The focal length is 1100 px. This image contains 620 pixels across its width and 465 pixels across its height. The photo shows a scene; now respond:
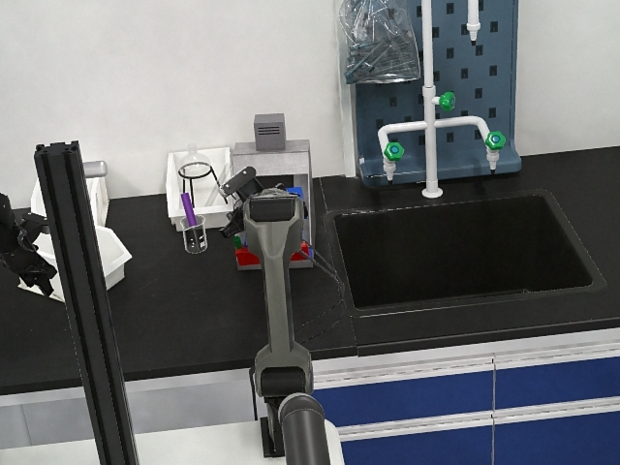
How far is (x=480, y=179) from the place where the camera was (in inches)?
106.62

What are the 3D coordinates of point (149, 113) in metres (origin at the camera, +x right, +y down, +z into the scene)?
(-0.387, -0.286, 2.652)

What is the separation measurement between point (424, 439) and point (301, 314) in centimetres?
37.1

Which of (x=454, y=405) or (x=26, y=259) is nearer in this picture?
(x=26, y=259)

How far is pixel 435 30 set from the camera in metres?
2.59

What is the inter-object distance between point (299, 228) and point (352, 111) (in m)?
0.94

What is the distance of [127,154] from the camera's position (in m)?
2.70

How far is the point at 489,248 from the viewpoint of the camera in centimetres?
267.4

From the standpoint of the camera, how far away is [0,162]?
2678 mm

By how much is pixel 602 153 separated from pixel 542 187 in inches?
9.34

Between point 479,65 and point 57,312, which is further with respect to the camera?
point 479,65

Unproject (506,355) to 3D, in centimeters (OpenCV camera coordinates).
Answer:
(39.2, 24.5, 221.3)

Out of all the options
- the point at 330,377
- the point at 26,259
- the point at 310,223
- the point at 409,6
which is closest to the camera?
the point at 26,259

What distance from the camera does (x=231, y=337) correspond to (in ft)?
7.23

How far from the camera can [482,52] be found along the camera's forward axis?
2627 mm

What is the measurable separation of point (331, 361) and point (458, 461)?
1.272 feet

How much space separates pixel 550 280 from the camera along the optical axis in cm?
257.8

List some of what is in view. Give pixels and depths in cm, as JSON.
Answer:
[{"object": "clear glass flask", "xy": [189, 162], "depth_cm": 254.4}, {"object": "clear beaker", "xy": [192, 233], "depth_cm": 246.5}]
